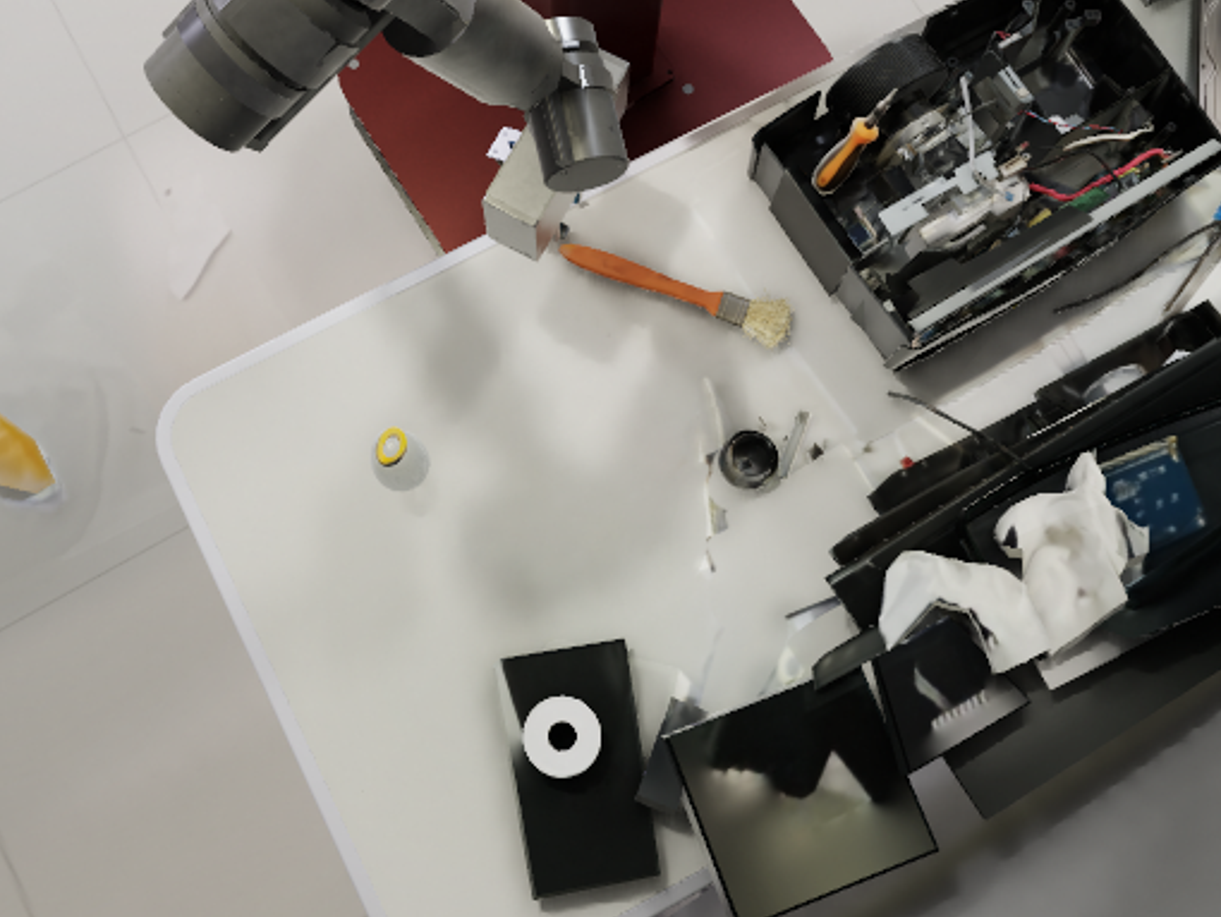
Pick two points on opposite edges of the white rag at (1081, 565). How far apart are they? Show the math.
True size ~ 9.7 cm
Edge pixels: (1031, 498), (1117, 612)
Size in pixels = sqrt((1117 - 1031)**2 + (612 - 498)**2) = 143 px
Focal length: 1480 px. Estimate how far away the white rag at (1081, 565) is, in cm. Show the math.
Distance from the camera = focal length * true size / size in pixels = 1480 * 9.7 / 143 = 100.4 cm
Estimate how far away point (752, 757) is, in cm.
106.1
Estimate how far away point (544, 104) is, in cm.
88.4
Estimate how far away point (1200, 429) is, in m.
1.10
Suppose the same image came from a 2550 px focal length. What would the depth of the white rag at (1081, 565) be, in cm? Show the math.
Distance from the camera = focal length * true size / size in pixels = 2550 * 9.7 / 143 = 173.0 cm
